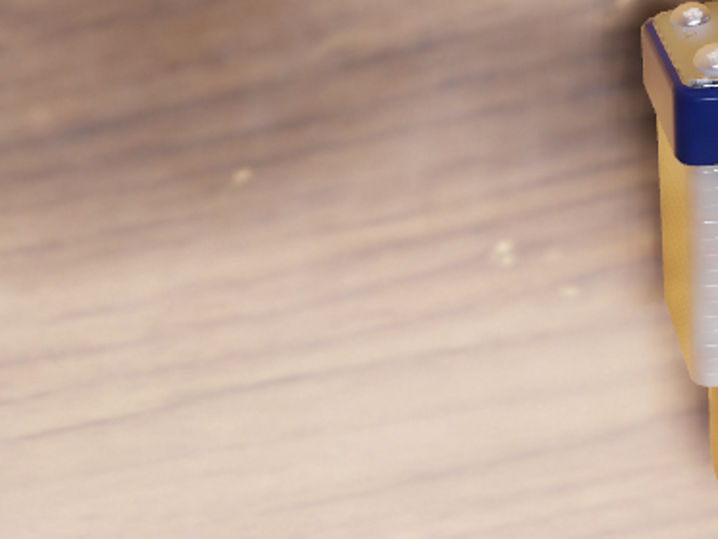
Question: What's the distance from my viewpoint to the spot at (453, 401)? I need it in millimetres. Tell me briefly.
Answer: Somewhere near 156 mm.

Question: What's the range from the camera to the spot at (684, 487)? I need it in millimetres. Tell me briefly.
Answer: Approximately 162 mm.

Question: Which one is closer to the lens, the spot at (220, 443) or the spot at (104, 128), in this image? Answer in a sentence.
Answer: That would be the spot at (104, 128).

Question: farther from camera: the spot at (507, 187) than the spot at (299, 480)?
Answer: No.

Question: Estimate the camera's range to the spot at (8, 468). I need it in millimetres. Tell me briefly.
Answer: Somewhere near 165 mm.

